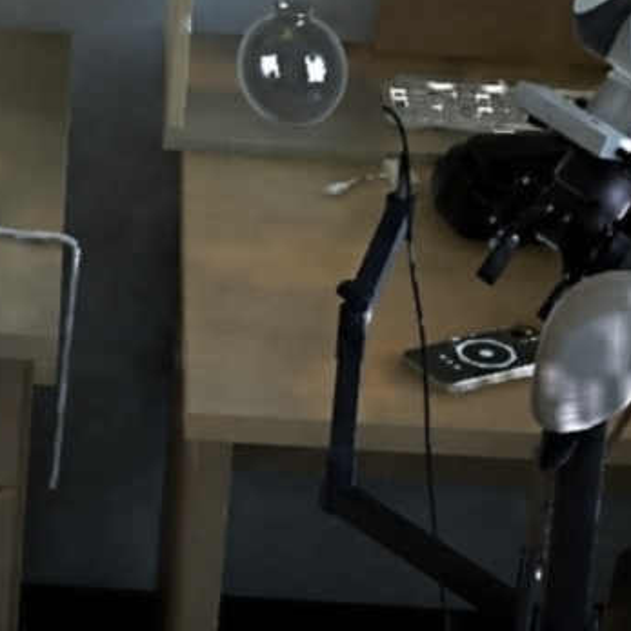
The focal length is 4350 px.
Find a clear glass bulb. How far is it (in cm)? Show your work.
Location: (302, 80)
Opposite edges: (252, 25), (334, 107)
Size in the image = √((334 - 252)² + (107 - 25)²) = 116 px
Real size ≈ 11.7 cm
Depth = focal length × real size / size in the image = 4350 × 11.7 / 116 = 438.8 cm
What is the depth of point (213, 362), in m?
3.914
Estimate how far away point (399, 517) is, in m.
3.432
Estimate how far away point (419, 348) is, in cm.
394.4
